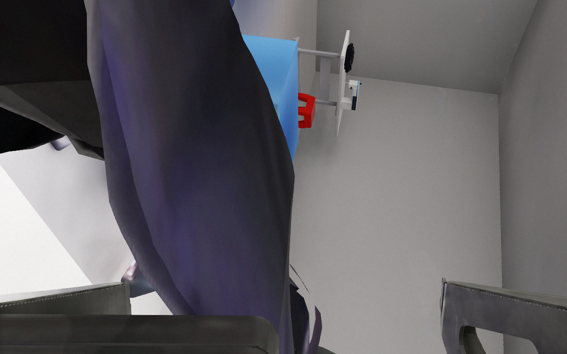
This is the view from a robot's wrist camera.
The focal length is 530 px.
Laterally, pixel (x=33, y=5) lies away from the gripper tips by 11.2 centimetres left.
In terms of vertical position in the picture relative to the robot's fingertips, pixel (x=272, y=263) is further up.
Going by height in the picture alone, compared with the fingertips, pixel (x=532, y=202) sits higher.
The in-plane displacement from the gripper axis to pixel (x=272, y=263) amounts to 0.5 centimetres left and 1.5 centimetres down.
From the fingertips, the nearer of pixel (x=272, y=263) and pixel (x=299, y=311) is pixel (x=272, y=263).
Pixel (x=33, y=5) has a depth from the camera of 23.6 centimetres.
